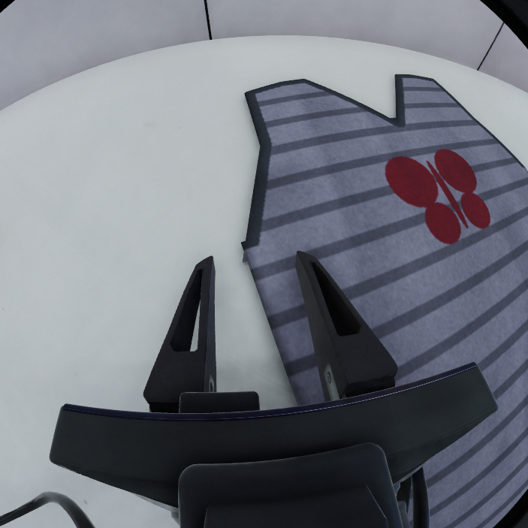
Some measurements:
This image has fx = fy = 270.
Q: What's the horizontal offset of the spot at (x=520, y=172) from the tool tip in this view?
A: 274 millimetres to the right.
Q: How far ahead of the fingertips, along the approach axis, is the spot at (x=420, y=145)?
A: About 89 millimetres along the axis.
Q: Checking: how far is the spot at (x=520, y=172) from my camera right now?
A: The camera is 175 millimetres from the spot at (x=520, y=172).
